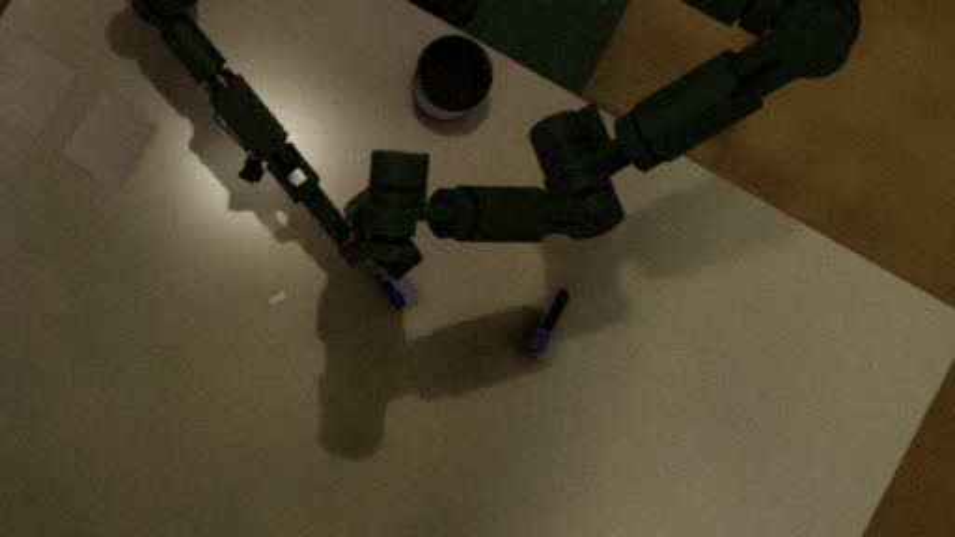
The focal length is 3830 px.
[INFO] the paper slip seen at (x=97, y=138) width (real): 8 centimeters.
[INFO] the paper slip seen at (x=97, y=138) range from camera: 456 centimeters.
